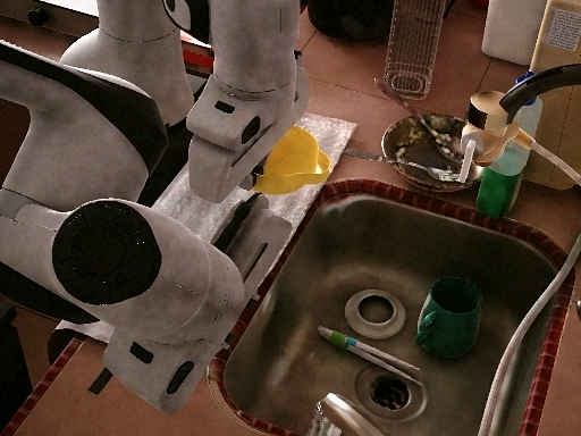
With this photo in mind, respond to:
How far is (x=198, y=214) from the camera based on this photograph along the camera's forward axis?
1.19 metres

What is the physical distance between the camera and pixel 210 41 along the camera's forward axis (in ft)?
3.07

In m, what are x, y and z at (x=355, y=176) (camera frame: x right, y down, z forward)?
(0.092, -0.058, 1.271)

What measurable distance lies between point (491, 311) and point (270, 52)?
0.58 m

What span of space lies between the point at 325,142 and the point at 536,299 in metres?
0.37

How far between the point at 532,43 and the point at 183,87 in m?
0.57

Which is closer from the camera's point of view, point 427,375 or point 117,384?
point 117,384

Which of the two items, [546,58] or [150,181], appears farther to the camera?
[150,181]

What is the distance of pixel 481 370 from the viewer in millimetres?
1229

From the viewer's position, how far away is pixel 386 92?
1330 mm

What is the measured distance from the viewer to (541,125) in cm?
117.1

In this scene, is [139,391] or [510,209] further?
[510,209]

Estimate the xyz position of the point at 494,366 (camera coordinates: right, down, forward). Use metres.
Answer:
(0.278, 0.202, 1.234)

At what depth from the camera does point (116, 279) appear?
1.911 feet

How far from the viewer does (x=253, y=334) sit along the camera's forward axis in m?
1.11

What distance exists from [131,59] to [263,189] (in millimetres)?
305

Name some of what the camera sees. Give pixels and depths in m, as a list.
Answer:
- white training chopsticks (325, 333): 1.237 m
- metal utensil (348, 151): 1.226 m

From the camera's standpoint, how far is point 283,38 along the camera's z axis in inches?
35.09
